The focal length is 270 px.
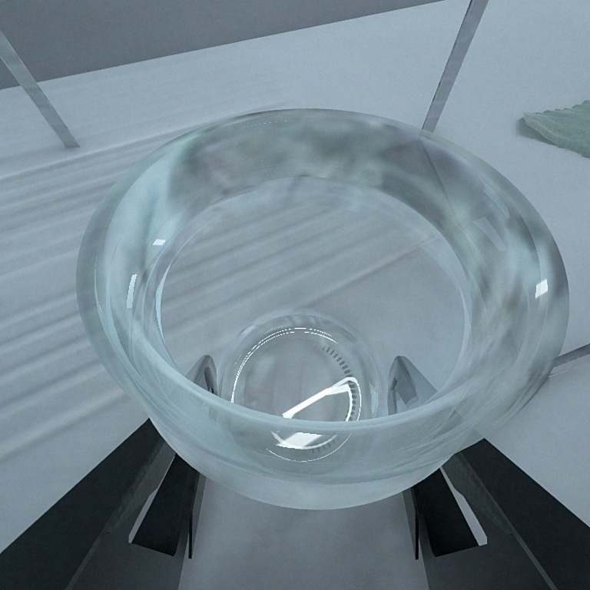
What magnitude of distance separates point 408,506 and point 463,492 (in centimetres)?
3.8

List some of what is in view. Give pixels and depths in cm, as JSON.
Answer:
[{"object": "clear glass jar", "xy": [359, 286], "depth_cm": 10.7}, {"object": "green cloth", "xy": [568, 131], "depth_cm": 25.1}]

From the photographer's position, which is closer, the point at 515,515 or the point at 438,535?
the point at 515,515

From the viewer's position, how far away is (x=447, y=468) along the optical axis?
0.071 m

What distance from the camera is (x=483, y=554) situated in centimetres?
6.0

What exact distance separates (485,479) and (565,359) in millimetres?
96

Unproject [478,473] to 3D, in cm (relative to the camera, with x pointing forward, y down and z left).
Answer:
(6.3, 4.1, -4.3)

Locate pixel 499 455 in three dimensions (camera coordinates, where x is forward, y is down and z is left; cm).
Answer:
(6.7, 4.0, -5.1)

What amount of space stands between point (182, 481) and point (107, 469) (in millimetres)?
37

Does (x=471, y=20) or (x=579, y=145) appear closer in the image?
(x=471, y=20)

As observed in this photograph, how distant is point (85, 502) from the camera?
2.23 inches

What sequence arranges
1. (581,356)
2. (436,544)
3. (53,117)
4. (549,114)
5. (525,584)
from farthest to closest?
(549,114)
(53,117)
(581,356)
(436,544)
(525,584)

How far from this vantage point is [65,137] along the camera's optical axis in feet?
0.784

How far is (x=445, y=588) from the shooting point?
76 millimetres

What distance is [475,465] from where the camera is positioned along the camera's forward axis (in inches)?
2.54

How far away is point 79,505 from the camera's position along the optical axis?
5.6 centimetres

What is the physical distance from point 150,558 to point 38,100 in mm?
314

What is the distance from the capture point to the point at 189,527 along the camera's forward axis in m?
0.088
